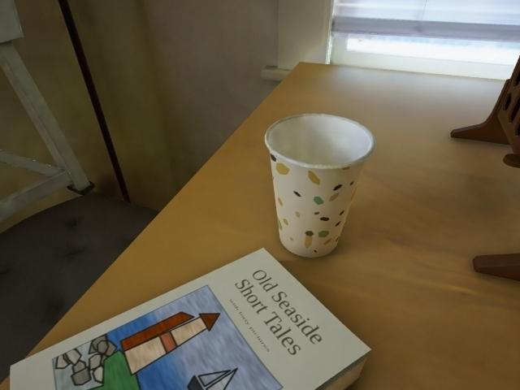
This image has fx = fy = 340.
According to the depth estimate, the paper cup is 33 cm from the camera.
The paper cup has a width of 7 cm.
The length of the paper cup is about 13 cm.
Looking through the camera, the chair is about 73 cm away.
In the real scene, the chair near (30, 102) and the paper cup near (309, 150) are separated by 69 cm, point to point.
